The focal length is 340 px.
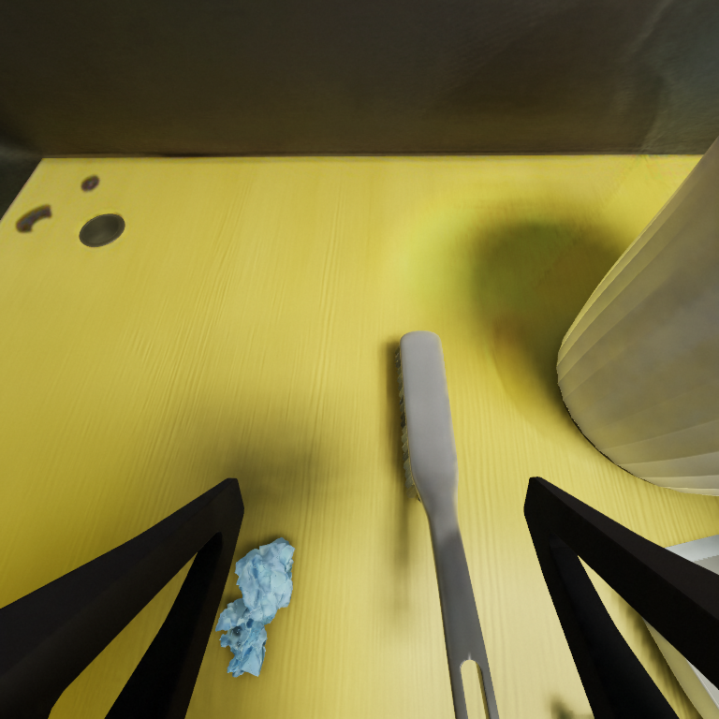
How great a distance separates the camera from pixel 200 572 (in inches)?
3.50

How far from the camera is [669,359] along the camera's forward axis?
191 mm

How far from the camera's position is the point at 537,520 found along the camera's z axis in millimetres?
95

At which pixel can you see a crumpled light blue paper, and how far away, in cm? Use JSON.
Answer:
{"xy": [245, 634], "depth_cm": 23.8}

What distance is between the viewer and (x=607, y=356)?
240 millimetres

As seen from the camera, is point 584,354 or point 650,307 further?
point 584,354

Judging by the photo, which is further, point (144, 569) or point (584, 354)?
point (584, 354)

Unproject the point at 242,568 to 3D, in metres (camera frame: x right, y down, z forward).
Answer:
(-0.086, 0.153, 0.250)

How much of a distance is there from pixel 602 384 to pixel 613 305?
0.058 meters

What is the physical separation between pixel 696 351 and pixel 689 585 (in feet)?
0.584

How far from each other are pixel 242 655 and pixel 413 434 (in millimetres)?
188

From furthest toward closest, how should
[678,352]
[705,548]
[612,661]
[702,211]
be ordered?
[705,548] → [678,352] → [702,211] → [612,661]

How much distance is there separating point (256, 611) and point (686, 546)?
326 millimetres

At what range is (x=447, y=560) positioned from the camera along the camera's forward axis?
203mm

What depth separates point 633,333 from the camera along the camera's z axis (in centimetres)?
21.4

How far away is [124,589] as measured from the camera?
0.196 ft

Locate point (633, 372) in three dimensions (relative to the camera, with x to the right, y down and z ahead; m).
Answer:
(0.175, 0.008, 0.219)

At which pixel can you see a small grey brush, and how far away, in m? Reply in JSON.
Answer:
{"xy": [414, 352], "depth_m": 0.283}

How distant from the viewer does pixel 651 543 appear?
65 millimetres
